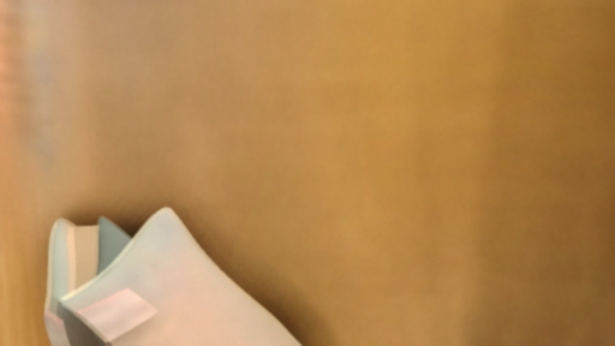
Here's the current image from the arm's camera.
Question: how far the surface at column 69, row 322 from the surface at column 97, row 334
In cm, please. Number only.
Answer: 0.7

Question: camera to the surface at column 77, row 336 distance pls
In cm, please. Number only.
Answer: 11.4

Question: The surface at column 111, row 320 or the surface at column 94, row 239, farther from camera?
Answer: surface at column 94, row 239

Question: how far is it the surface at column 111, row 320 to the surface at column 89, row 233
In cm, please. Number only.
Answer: 3.1

